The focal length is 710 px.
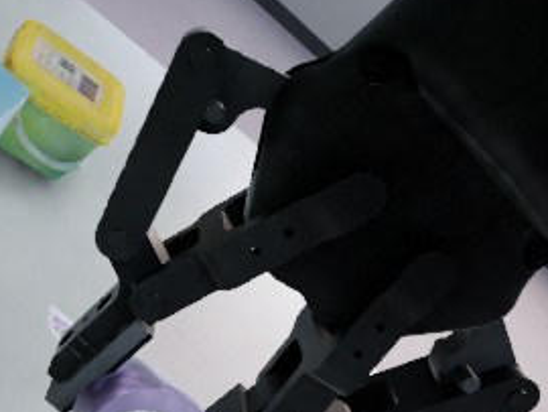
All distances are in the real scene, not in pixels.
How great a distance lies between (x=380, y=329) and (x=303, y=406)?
3.1 centimetres

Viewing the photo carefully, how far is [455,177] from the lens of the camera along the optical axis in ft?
0.586

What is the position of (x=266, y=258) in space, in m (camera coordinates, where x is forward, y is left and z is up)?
(0.173, 0.002, -0.013)

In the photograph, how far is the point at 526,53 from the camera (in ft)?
0.492

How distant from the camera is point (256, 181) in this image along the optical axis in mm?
178

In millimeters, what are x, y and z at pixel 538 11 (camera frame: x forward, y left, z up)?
(151, -50, 37)

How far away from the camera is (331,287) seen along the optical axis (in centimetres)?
18.3

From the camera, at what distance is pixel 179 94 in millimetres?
165

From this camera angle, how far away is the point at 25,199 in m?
0.425

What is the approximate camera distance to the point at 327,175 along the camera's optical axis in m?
0.174

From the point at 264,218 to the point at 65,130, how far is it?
0.951 ft

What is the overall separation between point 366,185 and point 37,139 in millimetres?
315

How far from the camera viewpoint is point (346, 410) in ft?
0.686
